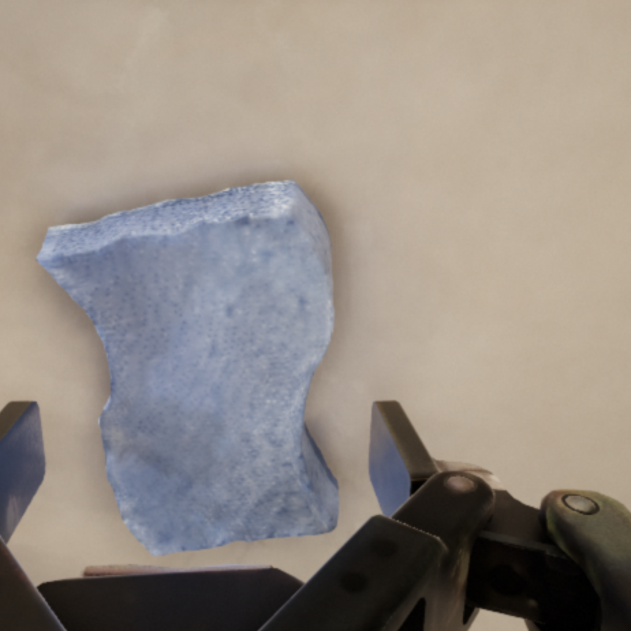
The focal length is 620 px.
For the next grasp on the point at (x=74, y=387), shift left or shift right? Tell me briefly.
From what I can see, left.
Which way is the point at (x=628, y=224), left or right of the gripper jaws? Tell me briefly.
Right, I think.
Relative to the gripper, where exactly is the point at (x=440, y=190): left/right, above/below, ahead/behind? Answer in a sentence.
It's 60 millimeters to the right, 59 millimeters up and 9 millimeters forward.
Project the fingertip-to-point at (x=74, y=387) vector onto the approach axis: how long is it? Tell me briefly.
I'd say 21 millimeters.
Estimate the distance between the camera and the point at (x=628, y=224). Tell me briefly.
The camera is 165 millimeters from the point at (x=628, y=224).
Which direction along the image's vertical axis must the gripper shift to point at the point at (x=628, y=224)? Answer in a sentence.
It has to go up to point at the point at (x=628, y=224).
